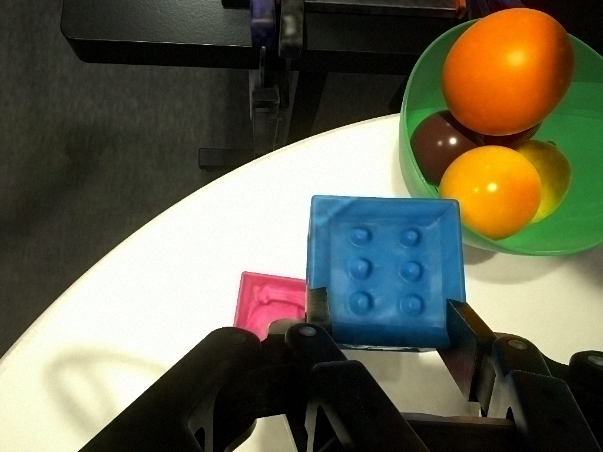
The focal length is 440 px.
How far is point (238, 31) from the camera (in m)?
0.430
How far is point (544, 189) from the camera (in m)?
0.278
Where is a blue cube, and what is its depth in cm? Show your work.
Position in the image: (374, 293)
Endpoints: (306, 271), (464, 276)
Span in pixels = √((464 - 306)² + (276 - 271)²) = 158 px
True span ≈ 5.6 cm
Distance = focal length · true span / span in pixels = 440 · 5.6 / 158 = 15.6 cm
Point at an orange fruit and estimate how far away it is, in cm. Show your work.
Position in the image: (509, 90)
Endpoints: (466, 30), (550, 113)
Span in pixels = √((550 - 466)² + (113 - 30)²) = 118 px
True span ≈ 6.7 cm
Distance = focal length · true span / span in pixels = 440 · 6.7 / 118 = 25.0 cm
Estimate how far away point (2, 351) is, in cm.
124.3
